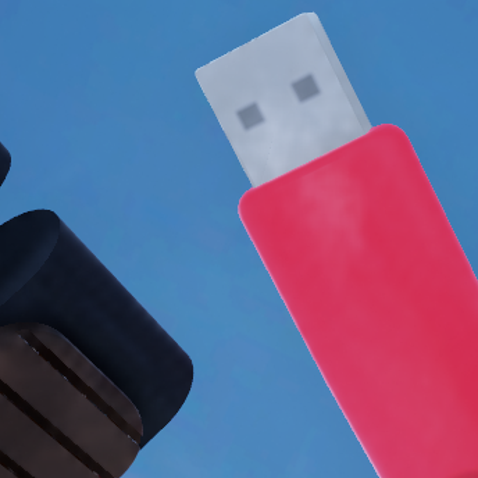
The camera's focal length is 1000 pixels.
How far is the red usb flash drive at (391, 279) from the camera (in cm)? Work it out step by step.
True size ≈ 1.7 cm
Endpoints: (297, 327), (459, 246)
Size in pixels = √((459 − 297)² + (327 − 246)²) = 181 px
Depth = focal length × true size ÷ size in pixels = 1000 × 1.7 ÷ 181 = 9.4 cm
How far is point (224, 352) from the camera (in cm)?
10.5
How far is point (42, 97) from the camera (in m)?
0.102
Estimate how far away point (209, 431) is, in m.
0.108
